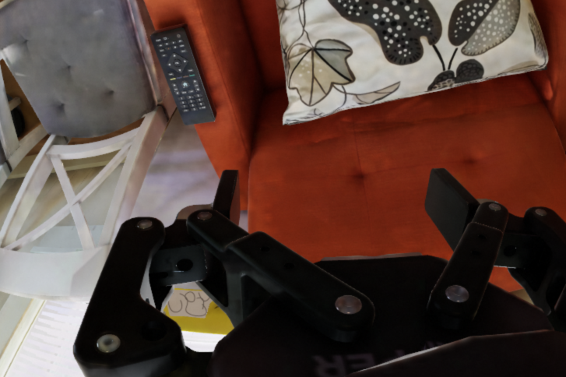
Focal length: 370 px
Would the remote control go between two walls 3 cm apart?
no
Depth of the cushion near (424, 4) from the viewer? Tell me briefly.
44.4 cm, roughly.
Given the gray seat cushion near (71, 39) and the remote control, return the one closer to the camera. Answer in a sentence.
It looks like the remote control is nearer.
